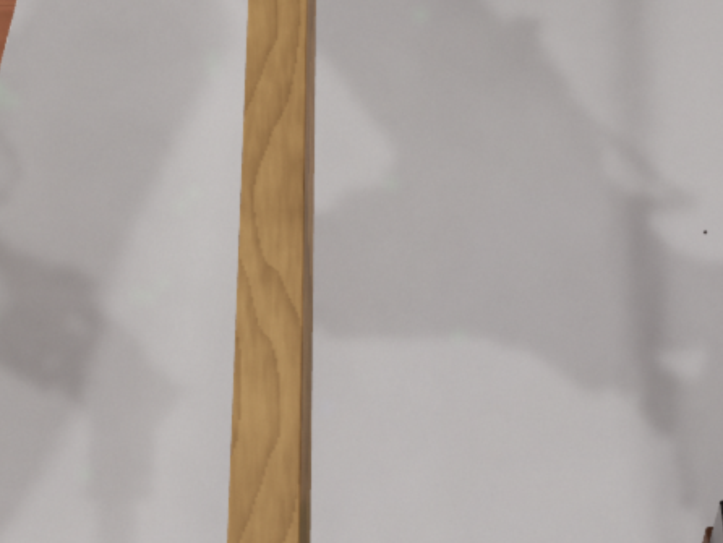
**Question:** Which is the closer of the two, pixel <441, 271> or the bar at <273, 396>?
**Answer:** the bar at <273, 396>

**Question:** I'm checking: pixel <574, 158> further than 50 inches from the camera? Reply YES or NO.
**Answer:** NO

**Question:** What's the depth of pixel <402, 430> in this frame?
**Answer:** roughly 19.3 inches

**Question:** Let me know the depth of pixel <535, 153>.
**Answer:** roughly 21.6 inches

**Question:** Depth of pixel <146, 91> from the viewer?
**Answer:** roughly 23.1 inches

